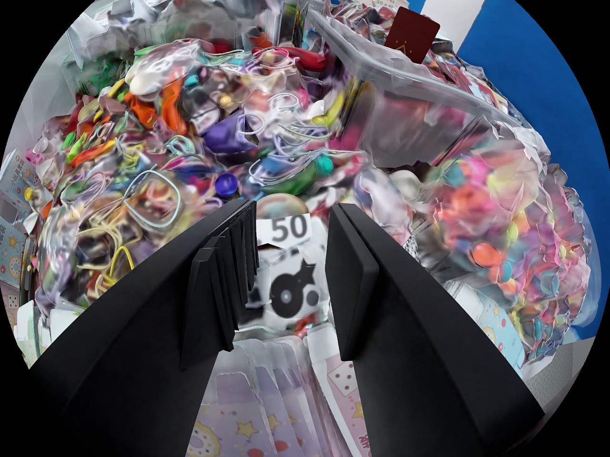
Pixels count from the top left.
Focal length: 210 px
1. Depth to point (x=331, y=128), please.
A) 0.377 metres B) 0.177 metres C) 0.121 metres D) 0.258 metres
B)
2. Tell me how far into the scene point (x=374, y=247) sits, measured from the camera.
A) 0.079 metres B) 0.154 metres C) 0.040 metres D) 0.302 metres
C)
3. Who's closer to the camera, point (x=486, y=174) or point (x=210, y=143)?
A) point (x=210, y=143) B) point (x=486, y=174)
B)
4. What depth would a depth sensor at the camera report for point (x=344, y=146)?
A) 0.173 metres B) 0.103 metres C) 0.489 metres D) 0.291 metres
A)
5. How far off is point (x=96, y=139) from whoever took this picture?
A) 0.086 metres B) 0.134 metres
B)
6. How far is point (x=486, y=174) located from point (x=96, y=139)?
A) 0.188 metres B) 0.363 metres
B)
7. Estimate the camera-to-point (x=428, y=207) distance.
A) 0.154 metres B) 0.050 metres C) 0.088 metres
A)
